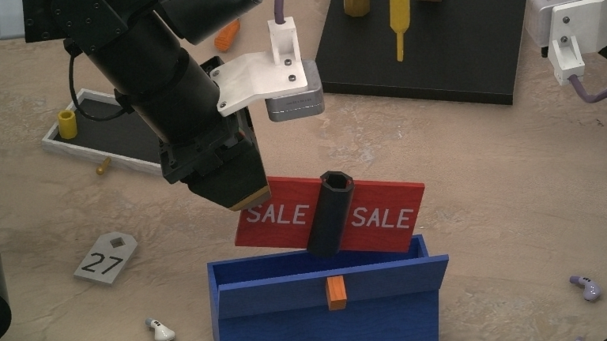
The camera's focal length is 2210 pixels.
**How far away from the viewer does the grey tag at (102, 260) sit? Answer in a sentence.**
From the lens, the grey tag at (102, 260) is about 1.89 metres away.

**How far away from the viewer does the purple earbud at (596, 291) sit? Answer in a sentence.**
From the lens, the purple earbud at (596, 291) is about 1.83 metres away.

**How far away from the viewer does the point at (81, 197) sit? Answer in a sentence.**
From the lens, the point at (81, 197) is about 1.97 metres away.

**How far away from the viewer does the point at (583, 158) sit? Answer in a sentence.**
From the lens, the point at (583, 158) is about 1.99 metres away.

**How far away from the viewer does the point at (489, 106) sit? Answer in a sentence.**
From the lens, the point at (489, 106) is about 2.05 metres away.

